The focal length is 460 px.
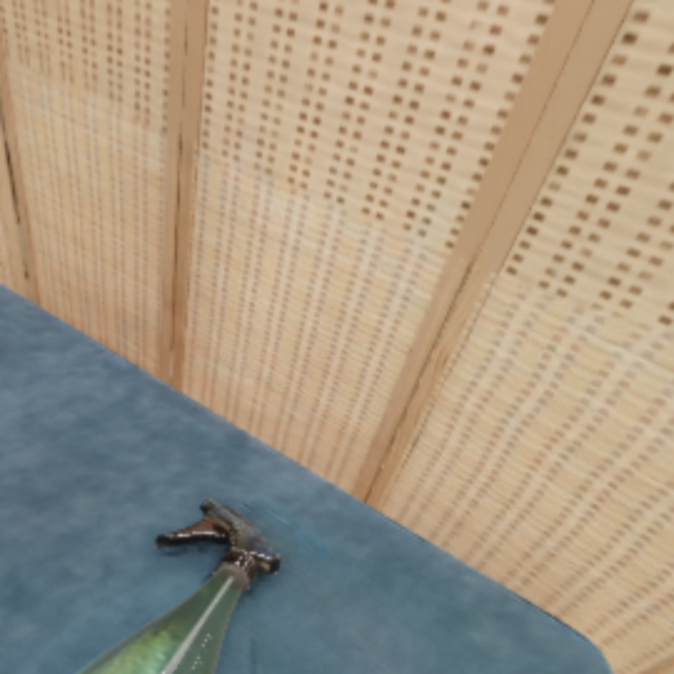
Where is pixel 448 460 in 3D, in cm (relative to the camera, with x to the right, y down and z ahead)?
(16.0, 21.1, 69.2)

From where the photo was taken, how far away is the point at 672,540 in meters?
0.53

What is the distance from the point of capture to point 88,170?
3.234 ft

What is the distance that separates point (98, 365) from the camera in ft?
1.79

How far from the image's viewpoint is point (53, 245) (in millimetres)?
1104

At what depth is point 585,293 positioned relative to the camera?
1.916 ft

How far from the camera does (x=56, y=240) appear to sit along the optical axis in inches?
43.09

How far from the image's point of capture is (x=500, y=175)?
62.6 centimetres

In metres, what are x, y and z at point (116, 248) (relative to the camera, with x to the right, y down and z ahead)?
(-0.452, -0.127, 0.993)

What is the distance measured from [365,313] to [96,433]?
0.42 metres

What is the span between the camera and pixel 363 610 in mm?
324

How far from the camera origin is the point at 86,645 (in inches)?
9.49

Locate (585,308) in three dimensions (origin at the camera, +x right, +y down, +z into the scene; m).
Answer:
(0.269, -0.001, 0.584)
